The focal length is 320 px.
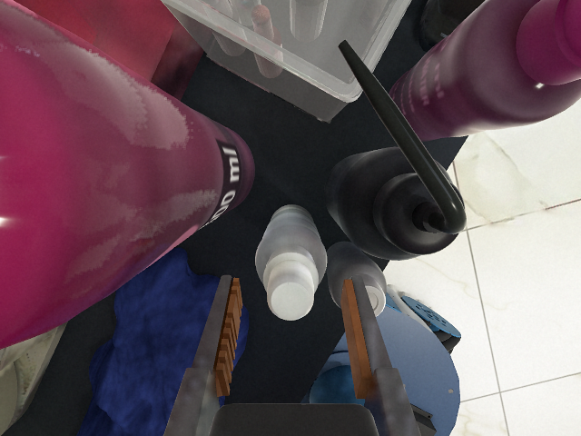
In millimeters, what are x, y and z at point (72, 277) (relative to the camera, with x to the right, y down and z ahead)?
(-35, 9, 50)

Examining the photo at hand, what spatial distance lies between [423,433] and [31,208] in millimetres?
955

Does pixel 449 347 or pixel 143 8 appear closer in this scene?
pixel 143 8

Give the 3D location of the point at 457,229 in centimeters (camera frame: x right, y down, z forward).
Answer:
(5.1, 0.3, 9.7)

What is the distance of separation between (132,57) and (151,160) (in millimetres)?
154

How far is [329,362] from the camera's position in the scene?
76.7 cm

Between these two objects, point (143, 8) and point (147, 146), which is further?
point (143, 8)

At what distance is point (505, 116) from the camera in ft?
0.403

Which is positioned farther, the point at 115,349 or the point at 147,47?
the point at 115,349

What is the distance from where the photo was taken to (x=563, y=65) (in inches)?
3.85

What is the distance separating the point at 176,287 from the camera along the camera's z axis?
241 millimetres

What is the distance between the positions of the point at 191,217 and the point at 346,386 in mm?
725

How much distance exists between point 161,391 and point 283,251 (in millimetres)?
184

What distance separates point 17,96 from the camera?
0.135ft

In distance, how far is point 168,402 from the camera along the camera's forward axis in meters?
0.236

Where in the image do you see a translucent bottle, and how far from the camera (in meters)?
[290,219], 0.172 meters

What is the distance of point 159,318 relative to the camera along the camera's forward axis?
0.757 feet

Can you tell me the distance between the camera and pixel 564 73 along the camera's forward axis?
101 mm
